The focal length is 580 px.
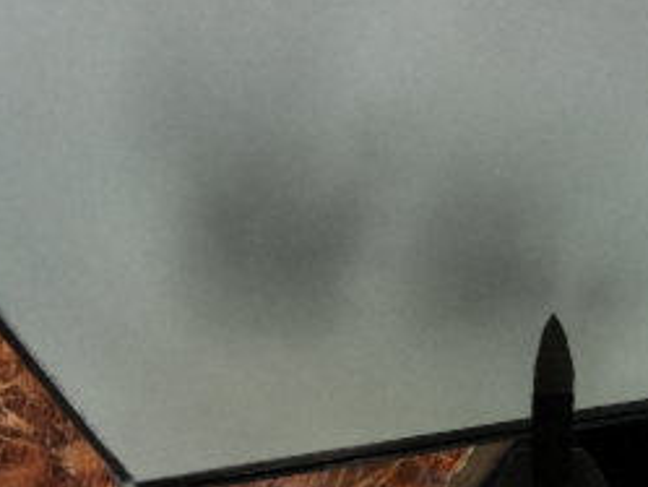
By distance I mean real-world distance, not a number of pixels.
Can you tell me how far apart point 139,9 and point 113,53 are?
0.041ft

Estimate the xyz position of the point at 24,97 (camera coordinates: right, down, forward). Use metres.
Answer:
(-0.061, -0.034, 0.158)

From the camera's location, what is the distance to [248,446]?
0.668 feet

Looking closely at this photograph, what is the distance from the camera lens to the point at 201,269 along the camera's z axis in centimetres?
17.1

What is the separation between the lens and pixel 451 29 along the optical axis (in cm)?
11.9

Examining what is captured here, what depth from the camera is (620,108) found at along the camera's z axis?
0.12 m

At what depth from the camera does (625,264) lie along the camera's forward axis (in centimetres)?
13.3

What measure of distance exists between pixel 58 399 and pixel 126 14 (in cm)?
12.2

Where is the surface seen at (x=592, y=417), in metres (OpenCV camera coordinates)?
(0.081, 0.054, 0.162)

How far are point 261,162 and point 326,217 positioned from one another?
0.02 m

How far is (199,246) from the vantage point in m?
0.17

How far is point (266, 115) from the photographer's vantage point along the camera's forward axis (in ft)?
0.47

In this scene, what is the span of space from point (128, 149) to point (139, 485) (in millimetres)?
122

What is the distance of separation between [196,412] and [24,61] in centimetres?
10.6

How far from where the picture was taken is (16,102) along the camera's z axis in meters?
0.16

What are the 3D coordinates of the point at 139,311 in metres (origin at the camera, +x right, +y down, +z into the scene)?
(-0.045, 0.018, 0.184)

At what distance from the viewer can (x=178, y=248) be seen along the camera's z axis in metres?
0.17
